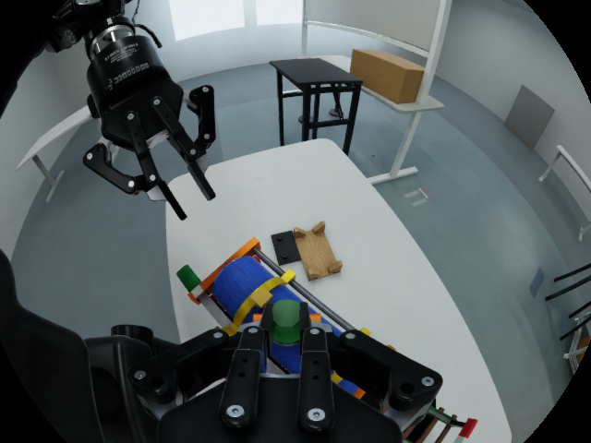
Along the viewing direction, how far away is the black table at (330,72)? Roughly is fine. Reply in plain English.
Looking through the camera, the black table at (330,72) is about 114 cm away.
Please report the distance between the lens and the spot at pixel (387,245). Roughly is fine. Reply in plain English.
From where the picture was taken, the spot at pixel (387,245) is about 50 cm away.
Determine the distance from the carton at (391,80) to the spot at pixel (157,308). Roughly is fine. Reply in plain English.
The Euclidean distance from the carton at (391,80) to the spot at pixel (157,308) measures 196 cm.
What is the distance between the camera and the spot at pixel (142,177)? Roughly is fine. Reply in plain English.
The estimated depth of the spot at pixel (142,177) from the camera is 15 cm.
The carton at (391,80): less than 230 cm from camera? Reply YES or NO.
YES.
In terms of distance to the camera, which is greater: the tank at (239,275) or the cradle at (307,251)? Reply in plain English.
Of the tank at (239,275) and the cradle at (307,251), the more remote from the camera is the cradle.
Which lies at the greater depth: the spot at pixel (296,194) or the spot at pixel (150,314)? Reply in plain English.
When the spot at pixel (296,194) and the spot at pixel (150,314) are compared by camera distance, the farther is the spot at pixel (150,314).
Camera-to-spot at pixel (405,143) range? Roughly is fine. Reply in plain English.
From where the picture was taken, the spot at pixel (405,143) is about 139 cm away.
